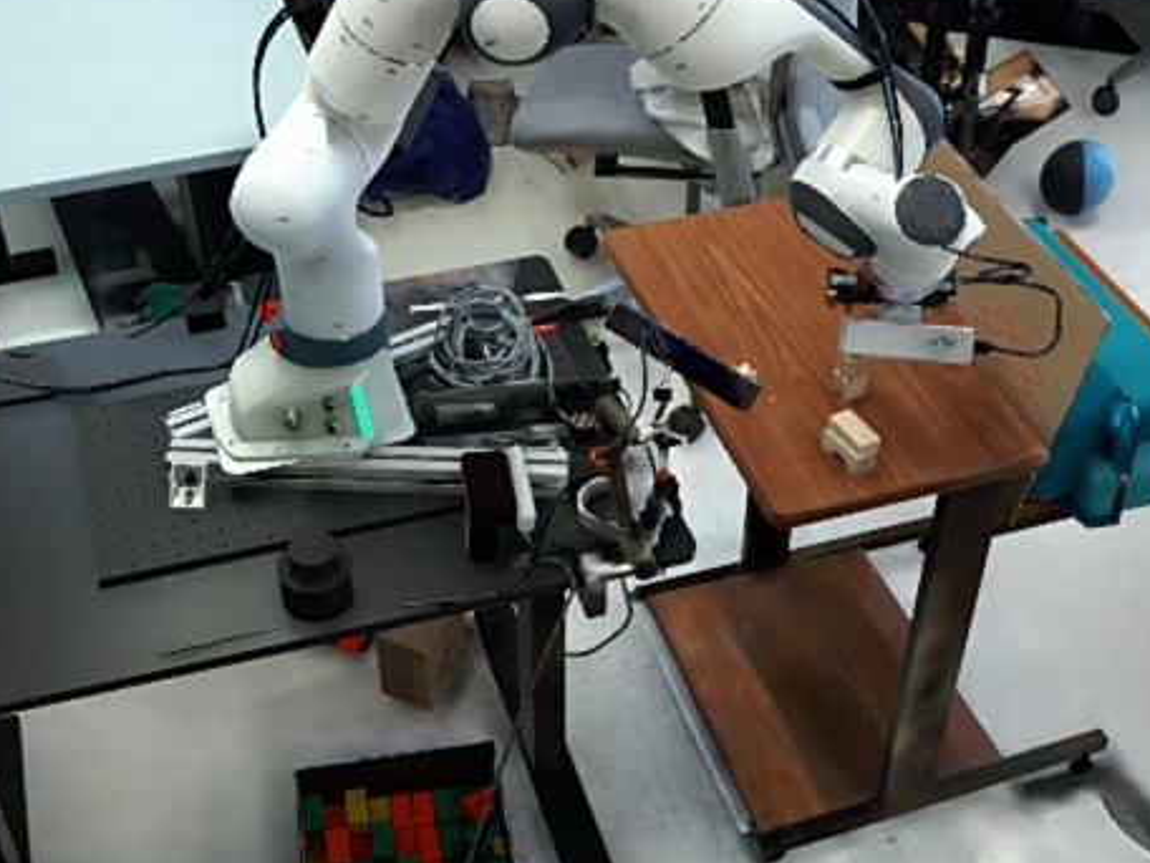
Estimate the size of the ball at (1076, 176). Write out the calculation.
Real size: about 16.1 cm
Opposite edges: (1076, 141), (1076, 217)
Apparent size = 217 - 141 = 76 px
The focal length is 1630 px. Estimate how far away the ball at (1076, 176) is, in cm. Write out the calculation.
Depth = focal length * real size / apparent size = 1630 * 16.1 / 76 = 345.3 cm
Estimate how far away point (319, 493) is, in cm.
186.4
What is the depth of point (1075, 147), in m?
3.519
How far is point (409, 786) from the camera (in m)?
2.458
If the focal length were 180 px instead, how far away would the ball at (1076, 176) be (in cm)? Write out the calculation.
Depth = focal length * real size / apparent size = 180 * 16.1 / 76 = 38.1 cm
